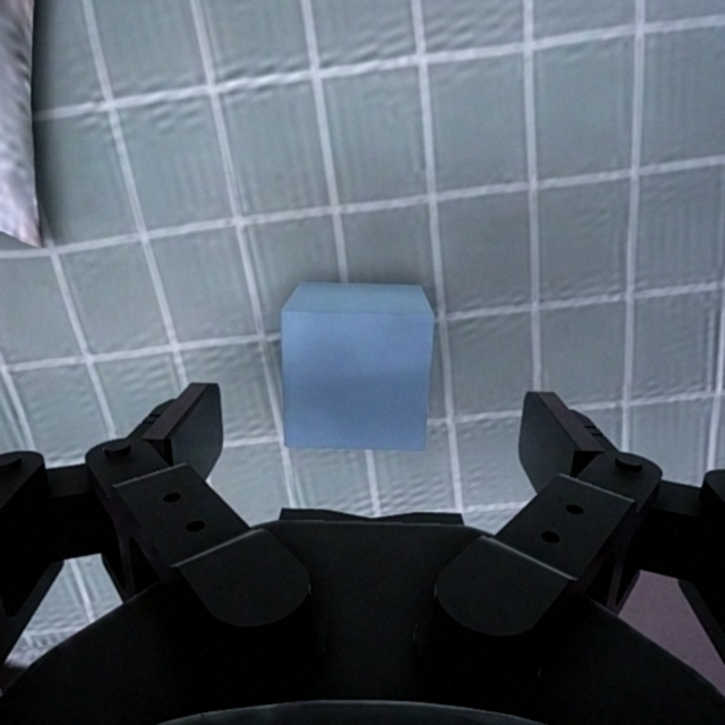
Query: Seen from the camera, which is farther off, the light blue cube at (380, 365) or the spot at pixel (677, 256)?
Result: spot at pixel (677, 256)
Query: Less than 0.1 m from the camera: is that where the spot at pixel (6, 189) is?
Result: nope
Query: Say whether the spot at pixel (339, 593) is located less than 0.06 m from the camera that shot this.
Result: nope
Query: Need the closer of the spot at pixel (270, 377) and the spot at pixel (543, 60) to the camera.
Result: spot at pixel (543, 60)
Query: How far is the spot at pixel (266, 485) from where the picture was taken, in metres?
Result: 0.255
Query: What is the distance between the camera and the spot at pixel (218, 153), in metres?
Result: 0.205
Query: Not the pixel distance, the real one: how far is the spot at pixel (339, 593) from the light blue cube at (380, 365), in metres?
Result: 0.112
